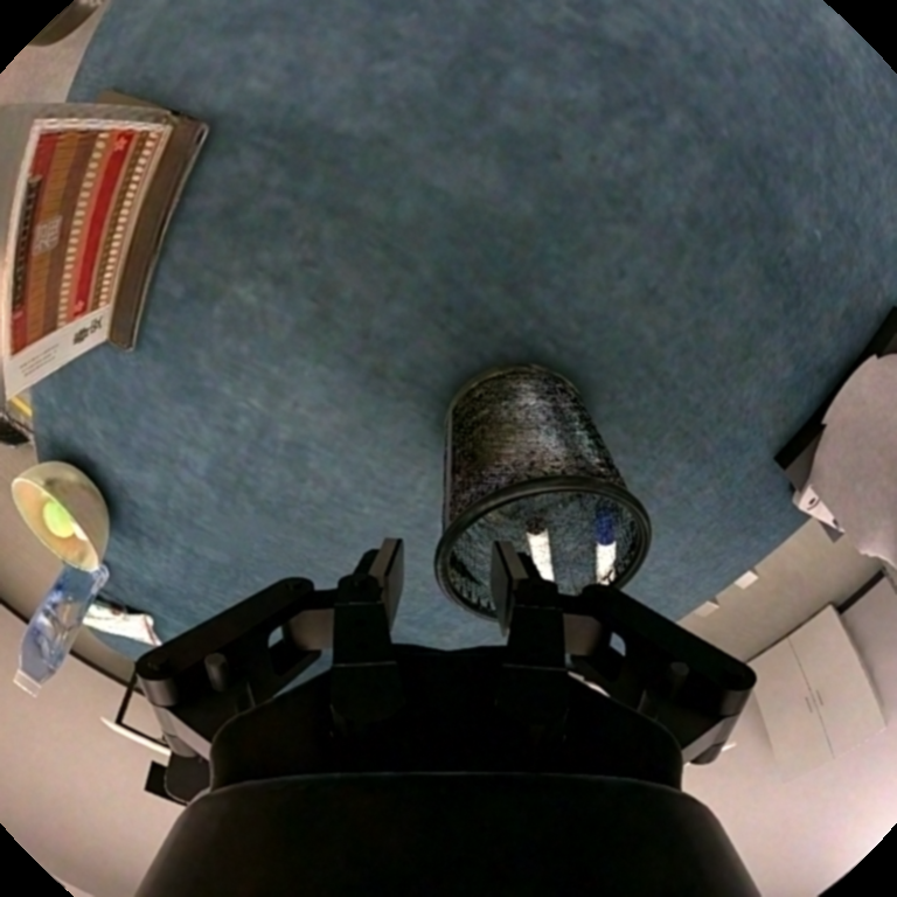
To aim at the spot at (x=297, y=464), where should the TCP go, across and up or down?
Left: 3.8 in and up: 0.9 in.

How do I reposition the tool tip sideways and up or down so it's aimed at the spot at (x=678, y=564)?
Right: 8.2 in and down: 3.2 in.

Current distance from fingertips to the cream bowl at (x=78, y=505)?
12.1 in.

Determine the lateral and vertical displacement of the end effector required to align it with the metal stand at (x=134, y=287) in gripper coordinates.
Left: 7.1 in and up: 5.3 in.

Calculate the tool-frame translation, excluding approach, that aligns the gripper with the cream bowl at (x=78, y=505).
Left: 11.7 in and down: 0.4 in.

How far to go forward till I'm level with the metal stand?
1.6 in.

